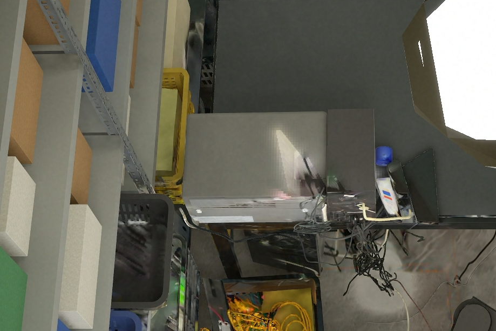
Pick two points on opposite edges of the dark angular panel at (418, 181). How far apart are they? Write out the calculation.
True span ≈ 18.7 cm
Edge pixels: (417, 156), (422, 223)
Span in pixels = sqrt((422 - 417)^2 + (223 - 156)^2) = 67 px
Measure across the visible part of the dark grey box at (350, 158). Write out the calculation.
True span ≈ 30.4 cm
Edge pixels: (350, 108), (351, 225)
Span in pixels = sqrt((351 - 350)^2 + (225 - 108)^2) = 117 px
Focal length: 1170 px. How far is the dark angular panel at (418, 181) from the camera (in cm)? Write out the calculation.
Depth = focal length * true span / span in pixels = 1170 * 18.7 / 67 = 326.6 cm
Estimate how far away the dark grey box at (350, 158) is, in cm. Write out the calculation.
Depth = focal length * true span / span in pixels = 1170 * 30.4 / 117 = 304.0 cm
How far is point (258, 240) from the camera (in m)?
3.59
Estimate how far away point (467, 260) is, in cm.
377.4
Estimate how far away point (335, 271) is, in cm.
379.9
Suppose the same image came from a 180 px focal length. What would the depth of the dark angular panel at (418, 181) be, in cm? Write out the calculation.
Depth = focal length * true span / span in pixels = 180 * 18.7 / 67 = 50.2 cm
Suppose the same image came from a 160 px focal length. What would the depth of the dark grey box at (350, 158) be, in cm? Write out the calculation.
Depth = focal length * true span / span in pixels = 160 * 30.4 / 117 = 41.6 cm
